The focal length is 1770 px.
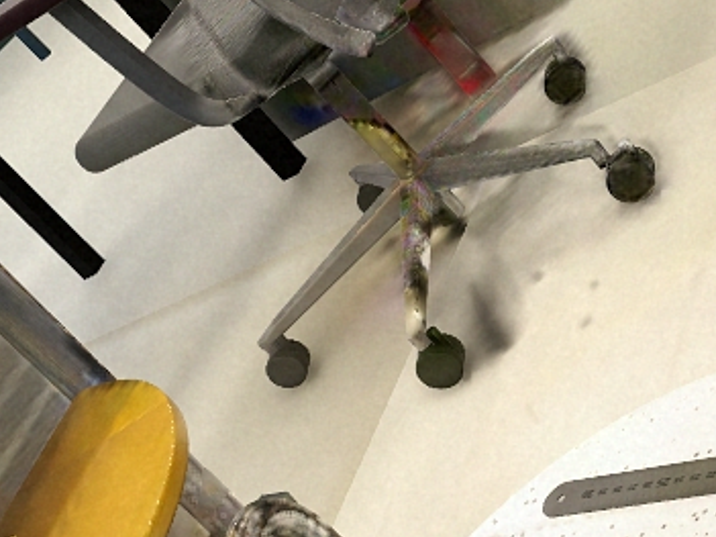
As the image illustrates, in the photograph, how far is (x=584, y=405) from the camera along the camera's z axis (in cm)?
214.2

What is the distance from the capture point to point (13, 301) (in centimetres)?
80.7

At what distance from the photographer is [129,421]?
0.756 meters

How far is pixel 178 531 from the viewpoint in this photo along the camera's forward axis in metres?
0.849

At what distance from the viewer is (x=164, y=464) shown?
0.697 meters

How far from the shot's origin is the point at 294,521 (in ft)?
2.533

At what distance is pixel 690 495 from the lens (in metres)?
0.884

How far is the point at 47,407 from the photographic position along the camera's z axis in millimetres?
815
